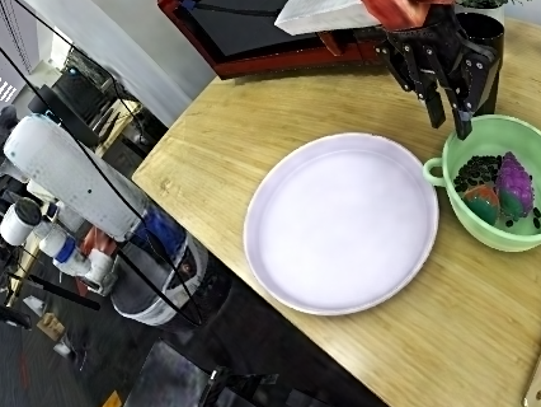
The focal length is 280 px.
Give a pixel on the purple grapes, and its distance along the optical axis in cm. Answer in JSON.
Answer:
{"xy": [516, 195], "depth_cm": 20.8}

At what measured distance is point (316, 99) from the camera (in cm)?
49.6

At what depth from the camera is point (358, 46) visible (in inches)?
16.44

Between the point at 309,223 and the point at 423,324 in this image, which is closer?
the point at 423,324

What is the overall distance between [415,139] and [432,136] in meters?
0.025

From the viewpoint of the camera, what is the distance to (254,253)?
36.2 centimetres

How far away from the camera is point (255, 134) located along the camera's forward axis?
20.68 inches

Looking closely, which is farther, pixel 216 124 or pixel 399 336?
pixel 216 124

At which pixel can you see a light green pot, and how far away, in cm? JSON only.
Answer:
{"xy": [484, 141], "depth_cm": 27.7}

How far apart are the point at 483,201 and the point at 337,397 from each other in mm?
960

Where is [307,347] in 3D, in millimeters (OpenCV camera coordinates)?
(169, 571, 1032)

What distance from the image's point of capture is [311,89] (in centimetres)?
52.1

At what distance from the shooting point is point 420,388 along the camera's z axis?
200 mm

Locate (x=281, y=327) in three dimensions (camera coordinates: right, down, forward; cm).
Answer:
(5.9, 52.7, 113.4)

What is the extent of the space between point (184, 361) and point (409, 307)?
0.323 metres

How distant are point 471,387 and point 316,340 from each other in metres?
0.174

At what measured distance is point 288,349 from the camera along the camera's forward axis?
3.486 feet

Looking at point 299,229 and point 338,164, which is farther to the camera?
point 338,164

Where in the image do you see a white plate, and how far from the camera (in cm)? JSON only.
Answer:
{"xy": [343, 199], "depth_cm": 35.5}

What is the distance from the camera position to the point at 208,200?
486mm
